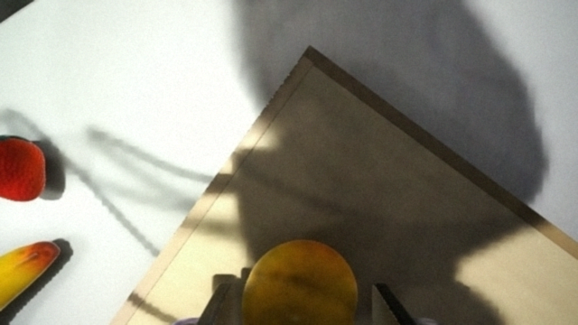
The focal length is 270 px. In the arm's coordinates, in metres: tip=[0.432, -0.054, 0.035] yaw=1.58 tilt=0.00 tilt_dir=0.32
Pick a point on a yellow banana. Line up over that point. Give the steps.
Yellow banana: pixel (16, 273)
Where the gripper would land: (299, 275)
Offset right in the image ≈ -0.201 m
Offset up in the image ≈ -0.011 m
Image right, in the arm's axes = (cos(yaw), sin(yaw)) = (cos(1.58), sin(1.58)) = (-0.009, 1.000)
Image up, in the arm's axes = (-sin(yaw), cos(yaw)) = (-1.000, -0.009)
Move = offset right × image right + offset up × image up = -0.201 × (-0.009, 1.000) + (-0.011) × (-1.000, -0.009) = (0.013, -0.201) m
New position = tip + move = (0.432, -0.054) + (0.013, -0.201) = (0.445, -0.255) m
Distance to move = √(0.013² + (-0.201)²) = 0.201 m
Lined up to begin with (within 0.02 m)? 0.201 ≥ 0.02, so no
